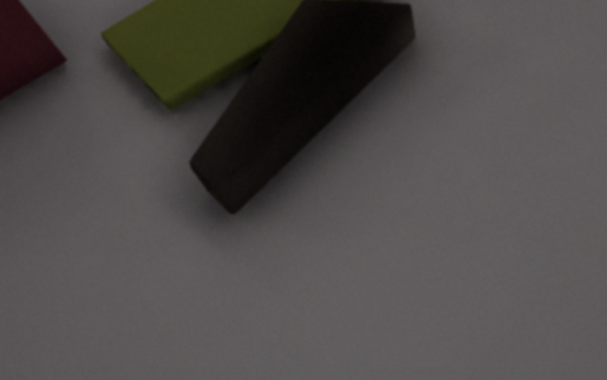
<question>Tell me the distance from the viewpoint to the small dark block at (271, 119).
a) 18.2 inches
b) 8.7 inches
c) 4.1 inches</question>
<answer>c)</answer>
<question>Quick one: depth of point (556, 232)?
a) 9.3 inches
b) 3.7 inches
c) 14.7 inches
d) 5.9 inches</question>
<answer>b)</answer>
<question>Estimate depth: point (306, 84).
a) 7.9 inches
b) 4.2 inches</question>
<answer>b)</answer>
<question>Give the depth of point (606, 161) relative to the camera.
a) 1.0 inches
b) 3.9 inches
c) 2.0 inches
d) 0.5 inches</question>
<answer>b)</answer>
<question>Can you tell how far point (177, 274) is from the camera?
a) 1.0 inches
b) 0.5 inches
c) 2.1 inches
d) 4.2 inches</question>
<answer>d)</answer>
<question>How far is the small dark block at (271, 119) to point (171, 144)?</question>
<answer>0.9 inches</answer>
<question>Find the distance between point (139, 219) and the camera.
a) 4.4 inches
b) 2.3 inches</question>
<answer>a)</answer>
